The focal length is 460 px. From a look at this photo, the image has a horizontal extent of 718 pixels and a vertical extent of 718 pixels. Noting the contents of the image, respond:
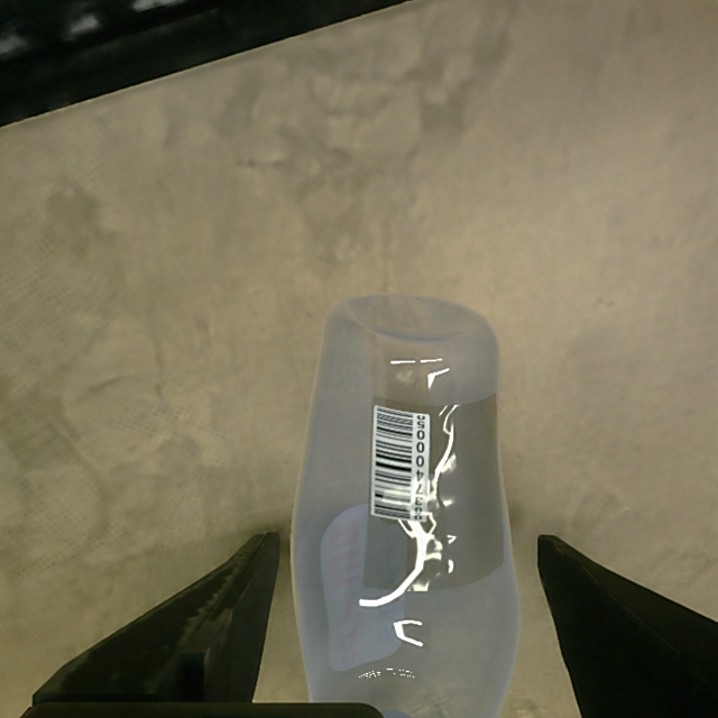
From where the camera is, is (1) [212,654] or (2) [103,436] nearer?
(1) [212,654]

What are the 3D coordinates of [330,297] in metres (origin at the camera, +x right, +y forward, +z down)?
(-0.009, 0.139, -0.018)

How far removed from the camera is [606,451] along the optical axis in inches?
6.18

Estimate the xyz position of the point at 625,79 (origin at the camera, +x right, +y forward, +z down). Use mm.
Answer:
(70, 121, -73)

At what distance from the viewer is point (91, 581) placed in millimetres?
172

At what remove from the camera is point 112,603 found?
0.176 metres

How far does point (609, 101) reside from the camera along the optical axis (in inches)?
4.84

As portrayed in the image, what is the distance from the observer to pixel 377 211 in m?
0.131

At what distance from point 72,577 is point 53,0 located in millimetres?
180

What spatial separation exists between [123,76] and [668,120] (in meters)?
0.150

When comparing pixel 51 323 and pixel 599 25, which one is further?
pixel 51 323

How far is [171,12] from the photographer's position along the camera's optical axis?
0.117 metres

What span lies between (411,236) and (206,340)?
0.227 ft

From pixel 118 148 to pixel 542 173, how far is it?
0.381 feet

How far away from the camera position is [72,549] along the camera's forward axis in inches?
6.60

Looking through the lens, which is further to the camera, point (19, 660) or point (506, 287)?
point (19, 660)

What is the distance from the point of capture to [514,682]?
0.628 ft
